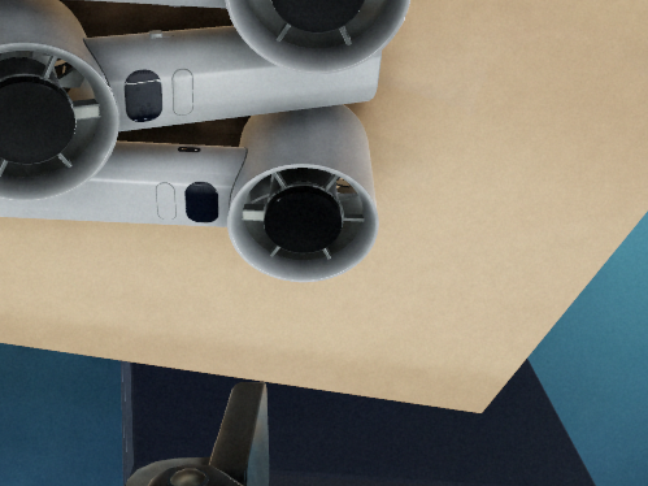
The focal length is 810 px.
Point [474, 329] and point [111, 425] differ in depth, and the closer of them is point [474, 329].
The camera's distance to point [505, 473] comes out to 28.6 inches.
The camera is separated from point [86, 129] by 11.2 inches.
